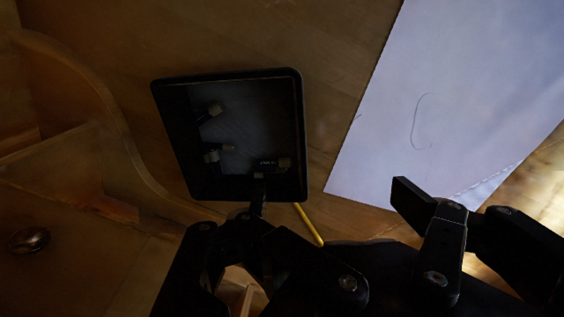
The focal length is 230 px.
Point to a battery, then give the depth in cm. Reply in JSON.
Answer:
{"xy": [200, 121], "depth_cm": 30.0}

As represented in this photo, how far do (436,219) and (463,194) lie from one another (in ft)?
0.970

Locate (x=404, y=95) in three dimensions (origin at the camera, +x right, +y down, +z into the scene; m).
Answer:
(0.143, -0.073, 0.263)

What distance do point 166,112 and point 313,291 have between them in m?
0.261

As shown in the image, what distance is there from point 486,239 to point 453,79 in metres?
0.213

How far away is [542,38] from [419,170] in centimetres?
17.3

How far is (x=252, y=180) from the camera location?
1.110 ft

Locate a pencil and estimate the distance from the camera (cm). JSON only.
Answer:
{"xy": [317, 237], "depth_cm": 39.2}

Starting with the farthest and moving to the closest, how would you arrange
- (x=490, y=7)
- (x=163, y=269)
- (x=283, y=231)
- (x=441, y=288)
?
(x=490, y=7), (x=163, y=269), (x=283, y=231), (x=441, y=288)

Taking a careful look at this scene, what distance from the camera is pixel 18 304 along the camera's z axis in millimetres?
144

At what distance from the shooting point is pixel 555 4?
0.206 metres

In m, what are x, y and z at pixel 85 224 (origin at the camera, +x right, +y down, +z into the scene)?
(-0.172, 0.058, 0.197)

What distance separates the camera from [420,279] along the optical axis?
0.217 feet

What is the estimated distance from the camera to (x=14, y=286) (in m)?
0.150

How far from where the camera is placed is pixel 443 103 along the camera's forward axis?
0.261 m

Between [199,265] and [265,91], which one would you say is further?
[265,91]

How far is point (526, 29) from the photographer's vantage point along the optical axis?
0.218 meters

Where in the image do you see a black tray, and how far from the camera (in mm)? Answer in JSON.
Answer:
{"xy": [252, 110], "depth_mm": 297}

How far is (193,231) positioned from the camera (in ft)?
0.331

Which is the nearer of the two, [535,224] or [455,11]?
[535,224]
